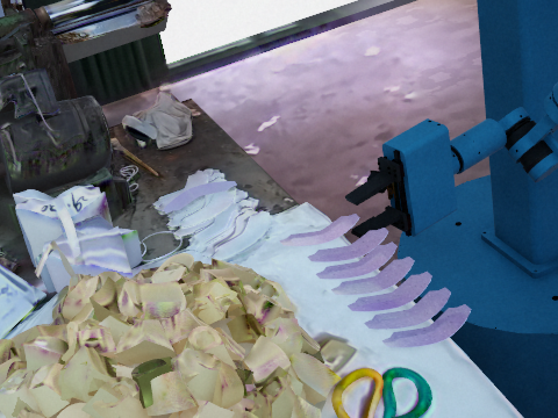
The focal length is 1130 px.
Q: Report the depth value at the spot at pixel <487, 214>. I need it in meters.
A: 2.26m
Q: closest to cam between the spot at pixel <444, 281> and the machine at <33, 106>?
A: the machine at <33, 106>
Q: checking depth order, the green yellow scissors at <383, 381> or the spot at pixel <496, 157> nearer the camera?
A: the green yellow scissors at <383, 381>
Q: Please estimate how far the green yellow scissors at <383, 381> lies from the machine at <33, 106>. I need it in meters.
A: 0.66m
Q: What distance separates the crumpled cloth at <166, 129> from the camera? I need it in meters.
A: 1.82m
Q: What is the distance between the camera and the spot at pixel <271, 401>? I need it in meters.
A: 1.16m
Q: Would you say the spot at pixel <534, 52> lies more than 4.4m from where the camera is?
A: no
